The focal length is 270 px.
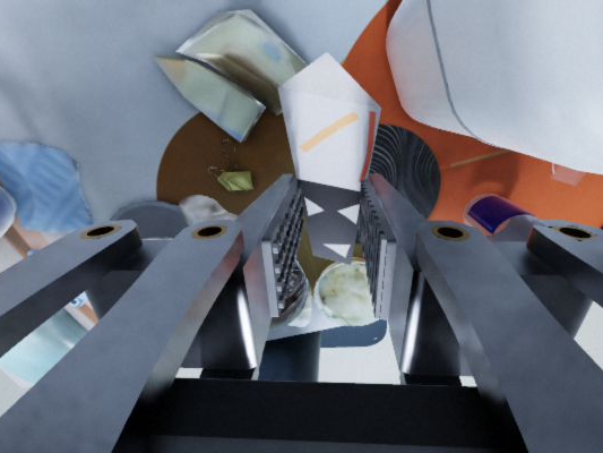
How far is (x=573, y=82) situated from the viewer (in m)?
0.078

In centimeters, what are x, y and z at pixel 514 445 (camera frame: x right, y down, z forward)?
(1.5, 1.5, 1.8)

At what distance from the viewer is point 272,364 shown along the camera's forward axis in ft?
1.556

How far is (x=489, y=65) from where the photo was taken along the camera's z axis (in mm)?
105

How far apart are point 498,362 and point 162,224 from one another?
1.486 feet

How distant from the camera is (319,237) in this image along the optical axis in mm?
109

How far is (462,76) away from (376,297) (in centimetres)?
13.3

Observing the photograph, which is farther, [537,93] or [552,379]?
[537,93]

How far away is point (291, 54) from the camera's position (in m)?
0.281

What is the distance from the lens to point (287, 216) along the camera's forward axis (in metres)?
0.074

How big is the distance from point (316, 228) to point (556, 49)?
96 millimetres

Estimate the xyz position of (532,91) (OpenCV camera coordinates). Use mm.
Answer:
(81, -47, 88)

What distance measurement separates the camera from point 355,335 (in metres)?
0.864

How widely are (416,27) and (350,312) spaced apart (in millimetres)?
349

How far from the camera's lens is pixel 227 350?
53mm

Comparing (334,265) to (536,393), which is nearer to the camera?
(536,393)

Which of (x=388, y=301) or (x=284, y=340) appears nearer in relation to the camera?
(x=388, y=301)

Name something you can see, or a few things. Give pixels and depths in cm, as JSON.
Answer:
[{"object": "small yellow-green box", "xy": [241, 178], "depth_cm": 35.1}, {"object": "small white packet", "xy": [338, 163], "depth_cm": 9.7}, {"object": "blue patterned cloth", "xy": [44, 185], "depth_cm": 41.3}]
